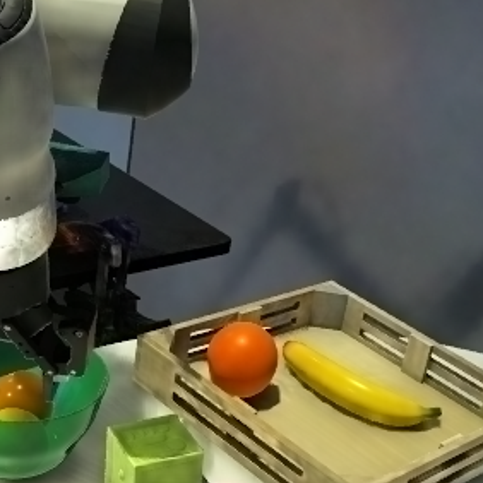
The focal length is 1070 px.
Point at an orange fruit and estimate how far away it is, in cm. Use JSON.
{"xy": [230, 363], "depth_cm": 103.4}
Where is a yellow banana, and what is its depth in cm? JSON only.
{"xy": [331, 377], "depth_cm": 108.0}
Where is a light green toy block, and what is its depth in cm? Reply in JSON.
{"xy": [158, 447], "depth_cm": 76.5}
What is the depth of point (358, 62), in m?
2.04
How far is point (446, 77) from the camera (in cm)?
190.5
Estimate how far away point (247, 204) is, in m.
2.35
